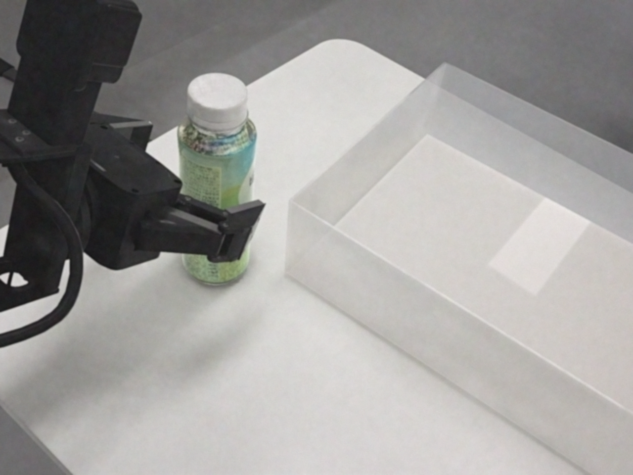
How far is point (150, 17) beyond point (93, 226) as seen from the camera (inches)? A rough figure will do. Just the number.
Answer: 72
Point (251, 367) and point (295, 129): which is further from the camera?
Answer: point (295, 129)
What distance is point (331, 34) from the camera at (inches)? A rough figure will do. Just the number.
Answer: 89
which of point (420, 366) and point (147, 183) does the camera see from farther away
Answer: point (420, 366)
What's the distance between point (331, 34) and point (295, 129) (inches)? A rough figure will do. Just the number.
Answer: 66
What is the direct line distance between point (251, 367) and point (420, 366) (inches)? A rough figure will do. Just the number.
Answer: 5
